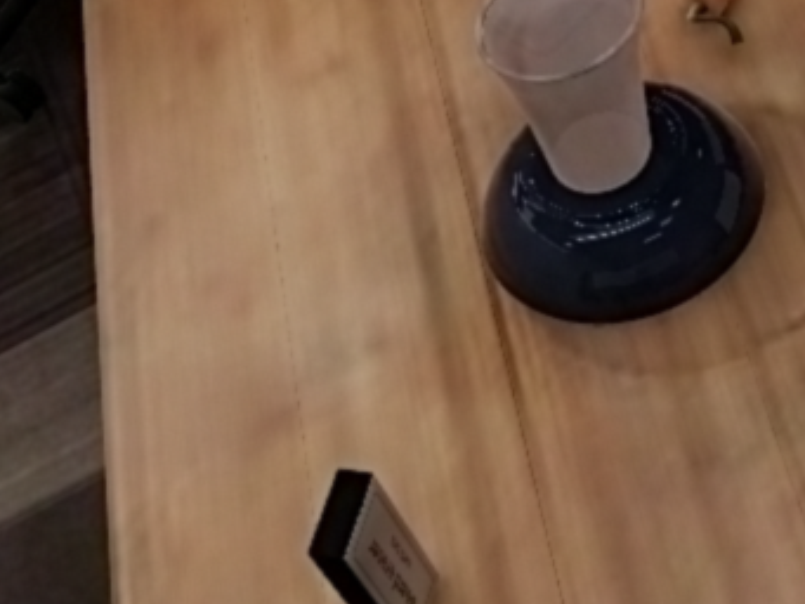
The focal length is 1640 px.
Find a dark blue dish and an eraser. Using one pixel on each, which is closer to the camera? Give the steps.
Dark blue dish: pixel (690, 180), depth ≈ 106.7 cm
Eraser: pixel (374, 534), depth ≈ 94.1 cm
Depths: 94.1 < 106.7
Closer to the camera: eraser
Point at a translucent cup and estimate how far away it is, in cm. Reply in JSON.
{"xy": [560, 15], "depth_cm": 104.6}
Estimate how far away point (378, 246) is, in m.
1.20
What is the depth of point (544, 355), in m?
1.10
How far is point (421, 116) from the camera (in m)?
1.25
